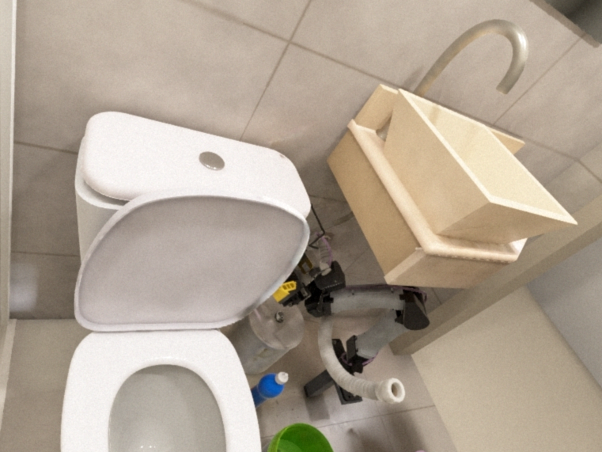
[INFO] the beige sink @ (414, 165)–the spot at pixel (310, 260) distance: 12 inches
[INFO] distance camera to the toilet lid @ (143, 259): 24 inches
[INFO] the toilet seat @ (88, 376) distance from lens: 27 inches
